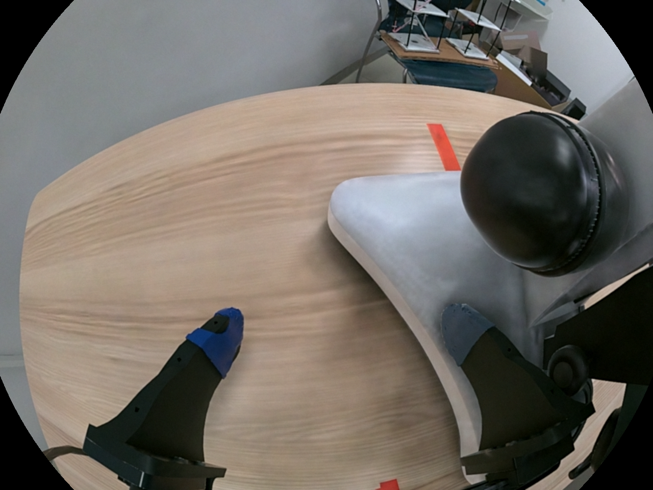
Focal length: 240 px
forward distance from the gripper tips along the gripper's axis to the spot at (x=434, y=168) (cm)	12.4
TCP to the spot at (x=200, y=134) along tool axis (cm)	16.1
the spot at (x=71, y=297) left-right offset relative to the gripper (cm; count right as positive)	-30.7
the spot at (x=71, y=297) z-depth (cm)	16.5
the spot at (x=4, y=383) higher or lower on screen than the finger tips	lower
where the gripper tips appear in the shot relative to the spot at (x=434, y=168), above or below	below
